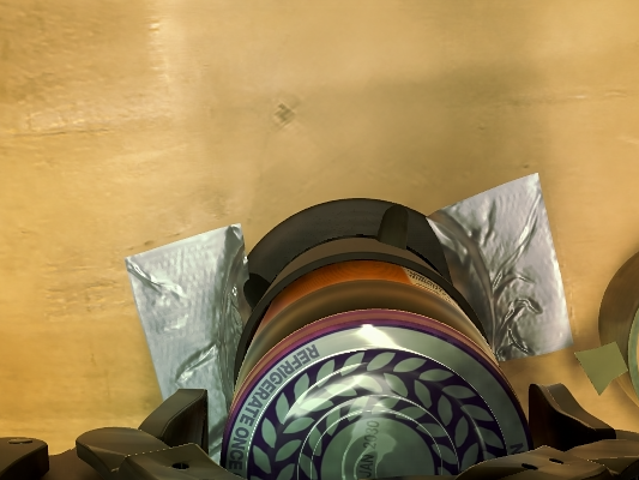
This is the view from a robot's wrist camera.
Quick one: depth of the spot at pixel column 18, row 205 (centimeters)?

about 27.6 centimeters

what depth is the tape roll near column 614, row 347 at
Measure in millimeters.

about 251 millimeters

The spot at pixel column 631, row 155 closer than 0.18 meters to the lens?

no

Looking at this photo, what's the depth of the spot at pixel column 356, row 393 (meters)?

about 0.143 meters

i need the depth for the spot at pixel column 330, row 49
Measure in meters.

about 0.268 meters

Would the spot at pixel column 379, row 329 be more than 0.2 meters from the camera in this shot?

no

